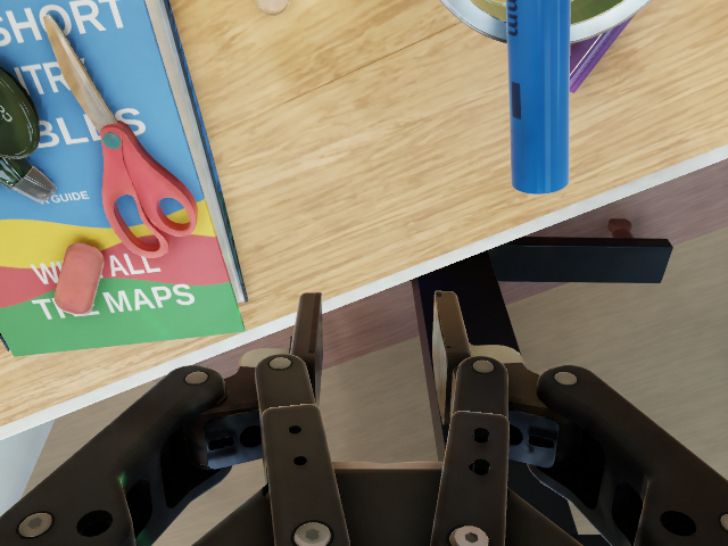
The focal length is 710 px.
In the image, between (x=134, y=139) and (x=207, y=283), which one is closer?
(x=134, y=139)

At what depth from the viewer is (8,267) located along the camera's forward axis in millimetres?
419

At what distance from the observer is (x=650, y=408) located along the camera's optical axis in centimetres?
161.7

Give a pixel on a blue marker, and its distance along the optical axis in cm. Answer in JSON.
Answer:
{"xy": [531, 91], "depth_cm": 20.7}

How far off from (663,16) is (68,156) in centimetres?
32.6

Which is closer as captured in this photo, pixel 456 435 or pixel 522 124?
pixel 456 435

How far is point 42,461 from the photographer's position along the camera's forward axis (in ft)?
5.415

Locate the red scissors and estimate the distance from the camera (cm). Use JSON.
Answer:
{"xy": [133, 178], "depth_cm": 37.6}

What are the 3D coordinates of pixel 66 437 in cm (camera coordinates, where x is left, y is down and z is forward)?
(67.6, 37.4, 160.7)

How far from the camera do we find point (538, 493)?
805 mm

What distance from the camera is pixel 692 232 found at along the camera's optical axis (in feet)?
4.398

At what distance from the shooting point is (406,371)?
1524mm

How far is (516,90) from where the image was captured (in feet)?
0.689

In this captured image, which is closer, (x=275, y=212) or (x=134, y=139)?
(x=134, y=139)

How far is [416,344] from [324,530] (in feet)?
4.510

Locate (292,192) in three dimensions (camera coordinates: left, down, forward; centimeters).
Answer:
(4.4, -4.9, 43.3)

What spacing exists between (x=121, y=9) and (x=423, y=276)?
2.782 ft

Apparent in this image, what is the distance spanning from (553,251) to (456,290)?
0.730 ft

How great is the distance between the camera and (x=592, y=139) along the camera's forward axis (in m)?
0.419
